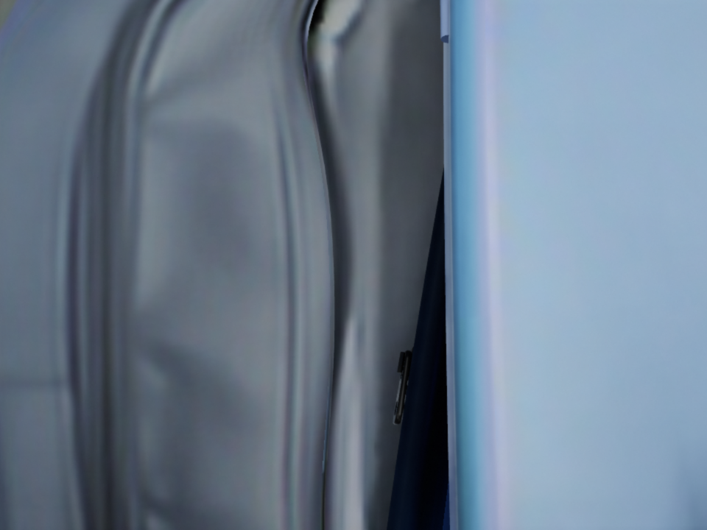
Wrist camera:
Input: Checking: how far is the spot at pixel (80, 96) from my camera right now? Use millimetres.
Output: 177
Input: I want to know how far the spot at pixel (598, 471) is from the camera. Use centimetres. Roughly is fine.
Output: 11
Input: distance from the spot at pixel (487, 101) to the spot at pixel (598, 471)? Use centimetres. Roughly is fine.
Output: 6
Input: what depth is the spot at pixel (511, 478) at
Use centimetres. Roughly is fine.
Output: 11
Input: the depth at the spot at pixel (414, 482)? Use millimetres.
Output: 142
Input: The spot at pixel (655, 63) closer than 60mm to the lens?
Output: nope
